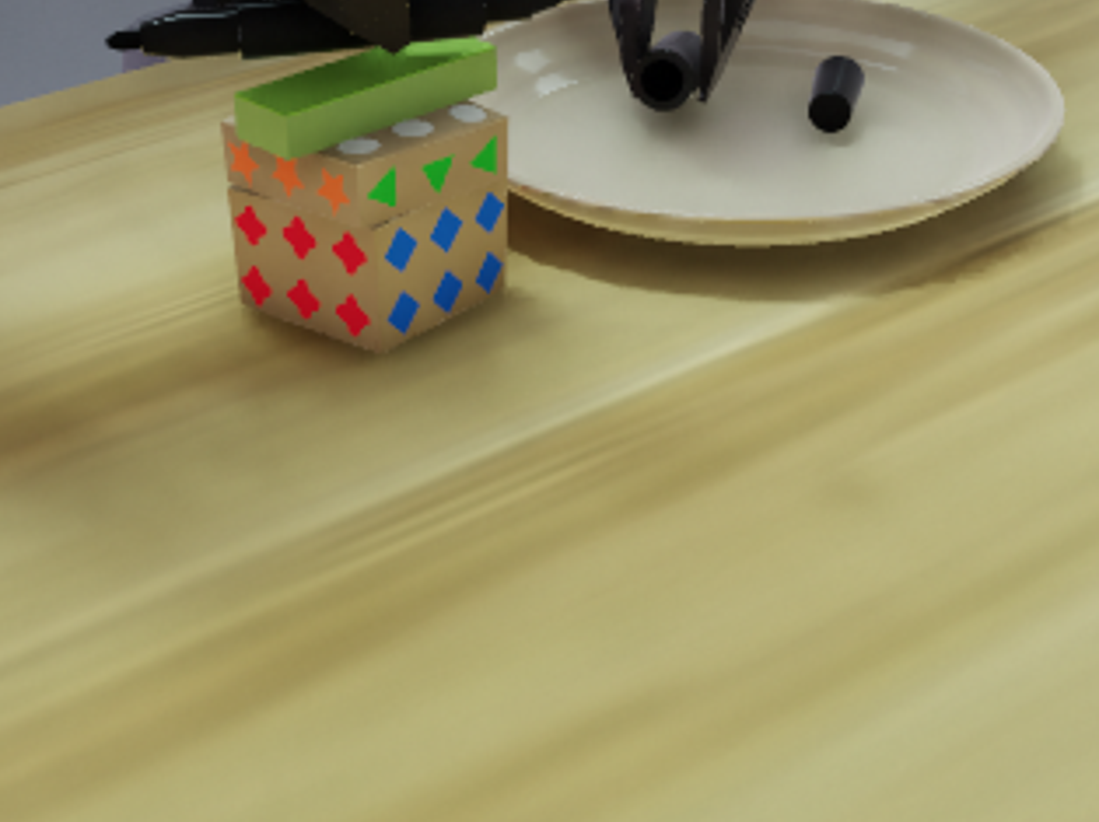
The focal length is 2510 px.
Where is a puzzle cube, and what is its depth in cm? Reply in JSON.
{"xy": [439, 204], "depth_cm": 66.4}
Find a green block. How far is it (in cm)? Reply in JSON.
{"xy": [453, 64], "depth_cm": 67.0}
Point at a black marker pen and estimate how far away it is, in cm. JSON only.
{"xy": [215, 29], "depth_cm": 64.9}
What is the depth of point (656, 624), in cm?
54.8
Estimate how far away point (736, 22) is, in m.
0.790
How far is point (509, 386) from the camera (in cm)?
64.8
